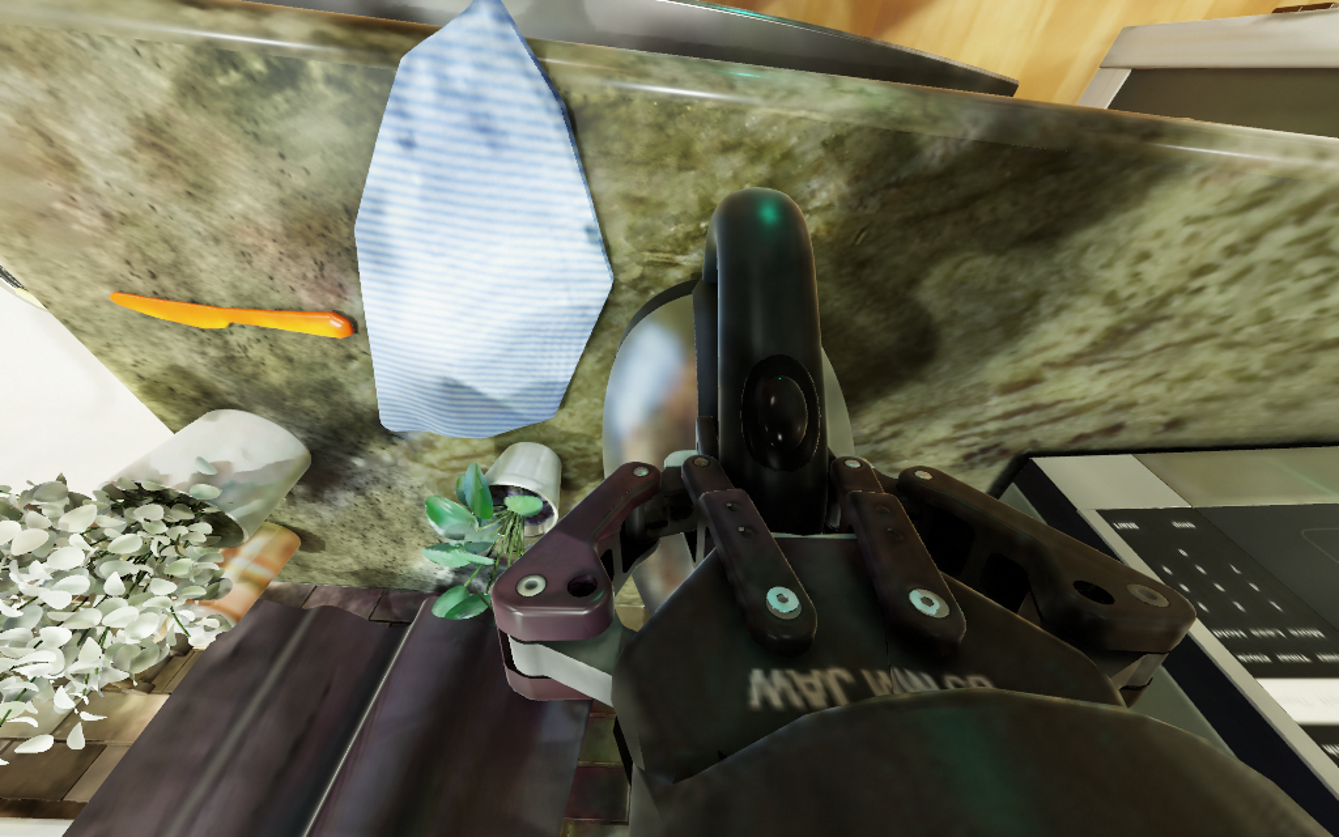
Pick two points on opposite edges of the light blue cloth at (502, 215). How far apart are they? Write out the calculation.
Real span ≈ 15.3 cm
Edges: (355, 237), (592, 202)
Span in the image = √((592 − 355)² + (237 − 202)²) = 240 px
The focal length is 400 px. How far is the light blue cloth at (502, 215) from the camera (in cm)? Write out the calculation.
Depth = focal length × real span ÷ span in the image = 400 × 15.3 ÷ 240 = 25.5 cm
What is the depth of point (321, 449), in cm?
40.7
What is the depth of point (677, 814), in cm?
4.2
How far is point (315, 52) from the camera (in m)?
0.207
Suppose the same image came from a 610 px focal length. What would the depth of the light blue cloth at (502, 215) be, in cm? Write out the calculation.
Depth = focal length × real span ÷ span in the image = 610 × 15.3 ÷ 240 = 38.9 cm
